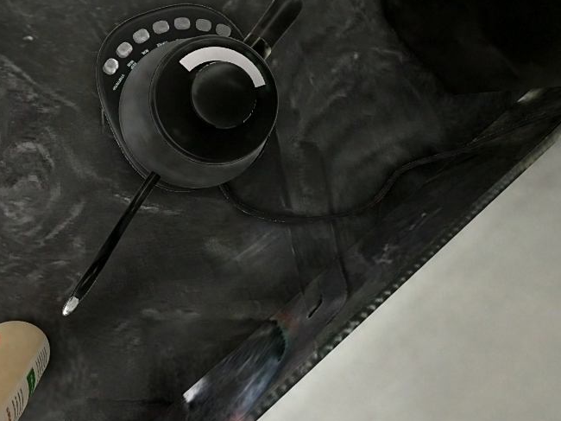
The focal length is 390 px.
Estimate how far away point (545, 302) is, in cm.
28.1
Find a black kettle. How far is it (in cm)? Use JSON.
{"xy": [198, 173], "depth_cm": 28.2}
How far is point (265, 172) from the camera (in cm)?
44.8
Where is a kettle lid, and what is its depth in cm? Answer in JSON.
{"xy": [208, 90], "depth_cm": 20.3}
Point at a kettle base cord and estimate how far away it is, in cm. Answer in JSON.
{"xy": [335, 216], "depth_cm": 46.7}
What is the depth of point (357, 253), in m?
0.461
